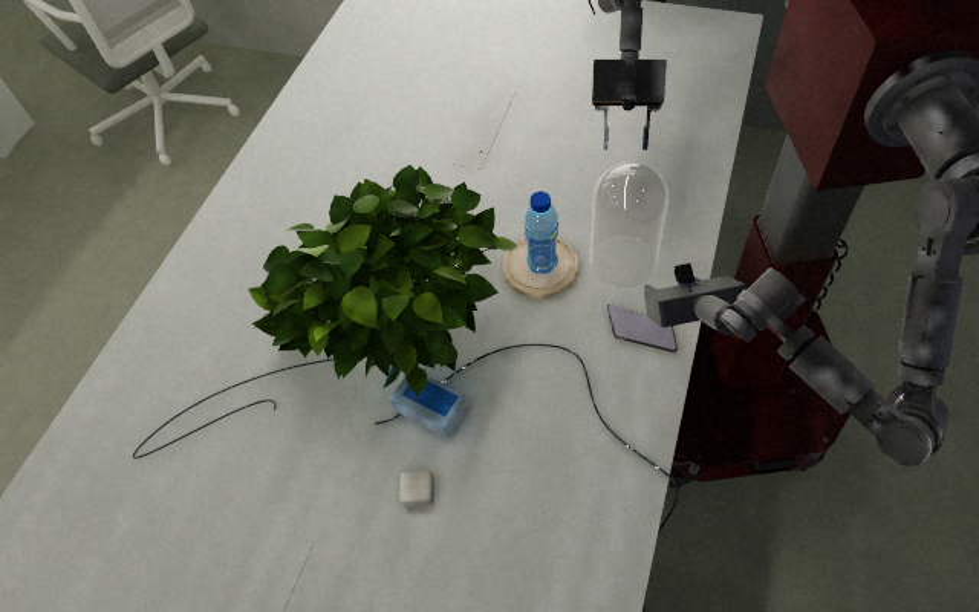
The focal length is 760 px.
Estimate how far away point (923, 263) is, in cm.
94.7
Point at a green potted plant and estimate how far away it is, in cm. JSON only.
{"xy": [348, 277], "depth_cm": 128.6}
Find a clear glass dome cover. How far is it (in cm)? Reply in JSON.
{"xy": [632, 244], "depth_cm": 149.5}
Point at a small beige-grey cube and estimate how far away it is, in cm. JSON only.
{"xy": [413, 482], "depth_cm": 137.5}
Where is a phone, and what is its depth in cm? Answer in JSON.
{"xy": [641, 334], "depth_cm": 154.4}
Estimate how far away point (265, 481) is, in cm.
143.6
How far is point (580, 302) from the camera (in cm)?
161.0
